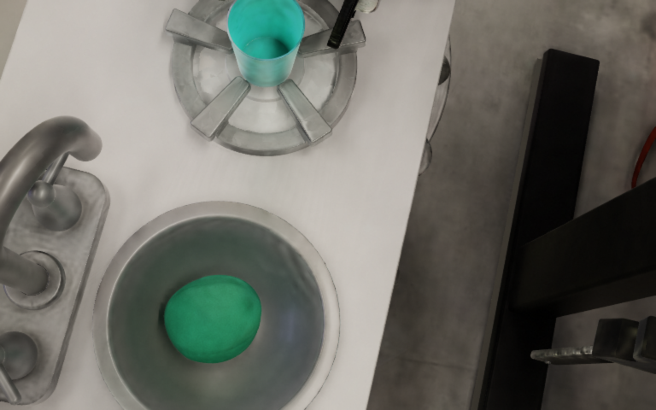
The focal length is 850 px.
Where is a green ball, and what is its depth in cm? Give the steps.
Position in the image: (230, 307)
Endpoints: (170, 340), (259, 296)
Apparent size = √((259 − 170)² + (340 − 296)²) = 99 px
Real size ≈ 6.8 cm
Distance = focal length × real size ÷ apparent size = 850 × 6.8 ÷ 99 = 58.4 cm
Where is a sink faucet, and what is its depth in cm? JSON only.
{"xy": [40, 145], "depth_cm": 43.0}
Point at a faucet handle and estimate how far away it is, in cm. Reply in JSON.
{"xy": [19, 356], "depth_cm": 52.4}
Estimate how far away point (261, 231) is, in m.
0.602
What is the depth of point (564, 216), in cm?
104.1
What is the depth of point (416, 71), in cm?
62.4
